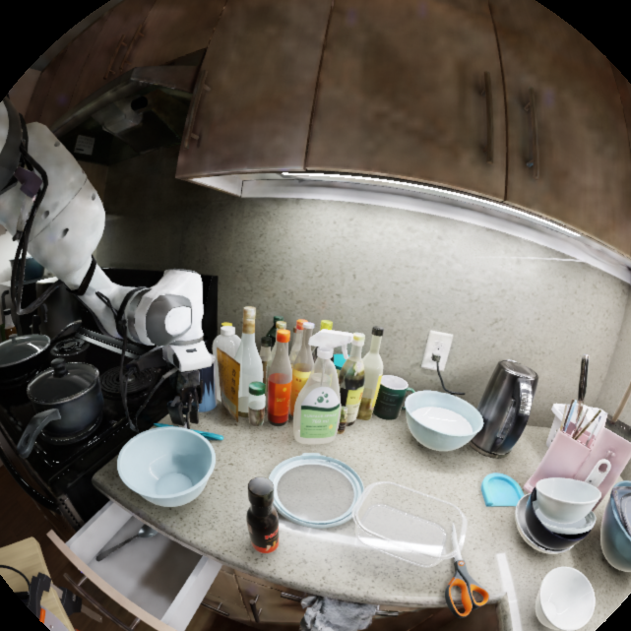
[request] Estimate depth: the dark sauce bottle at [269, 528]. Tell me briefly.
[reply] 28.9 centimeters, roughly.
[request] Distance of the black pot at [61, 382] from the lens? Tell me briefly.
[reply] About 39.3 centimeters from the camera.
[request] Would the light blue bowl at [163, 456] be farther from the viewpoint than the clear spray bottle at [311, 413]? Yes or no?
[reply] No.
